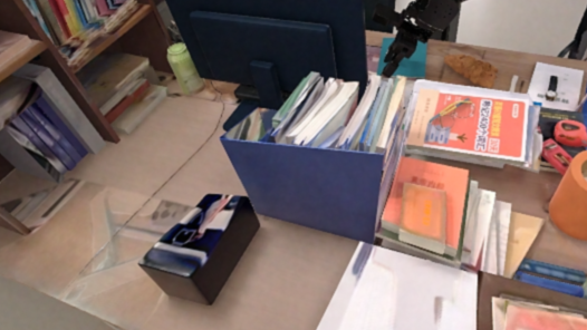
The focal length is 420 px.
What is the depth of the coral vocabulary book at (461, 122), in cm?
96.2
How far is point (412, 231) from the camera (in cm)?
74.4
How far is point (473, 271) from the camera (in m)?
0.809
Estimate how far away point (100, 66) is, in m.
1.343
